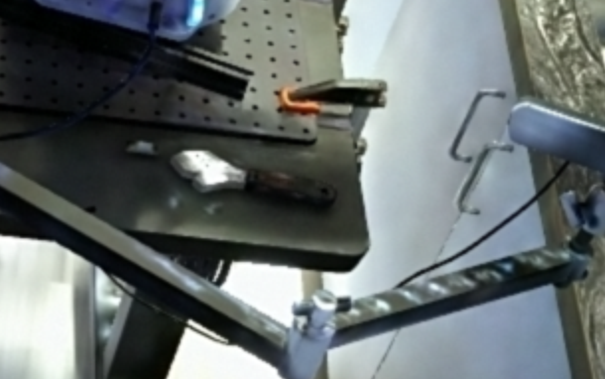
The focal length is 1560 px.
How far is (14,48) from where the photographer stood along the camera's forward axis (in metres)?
1.529

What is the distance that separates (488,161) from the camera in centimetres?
170.0

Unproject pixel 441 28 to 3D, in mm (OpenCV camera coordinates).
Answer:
(175, -202, 1960)

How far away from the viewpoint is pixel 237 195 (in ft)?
4.866

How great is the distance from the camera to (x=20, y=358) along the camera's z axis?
7.284ft

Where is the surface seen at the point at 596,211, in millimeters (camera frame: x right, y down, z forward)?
(209, 16, 1110)

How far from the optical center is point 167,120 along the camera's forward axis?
1.517 metres

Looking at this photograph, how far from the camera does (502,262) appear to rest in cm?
112.1

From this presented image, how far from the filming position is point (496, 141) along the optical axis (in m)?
1.691

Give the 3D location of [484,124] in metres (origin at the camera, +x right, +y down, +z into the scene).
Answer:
(0.204, -0.073, 1.739)

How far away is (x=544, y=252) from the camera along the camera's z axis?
113.9 cm

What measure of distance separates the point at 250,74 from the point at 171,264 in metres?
0.530

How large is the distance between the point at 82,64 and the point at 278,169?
22.2cm

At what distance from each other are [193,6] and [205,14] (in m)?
0.028

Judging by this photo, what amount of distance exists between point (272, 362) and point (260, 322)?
0.029m

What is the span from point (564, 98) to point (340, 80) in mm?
227

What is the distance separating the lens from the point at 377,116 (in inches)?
85.47
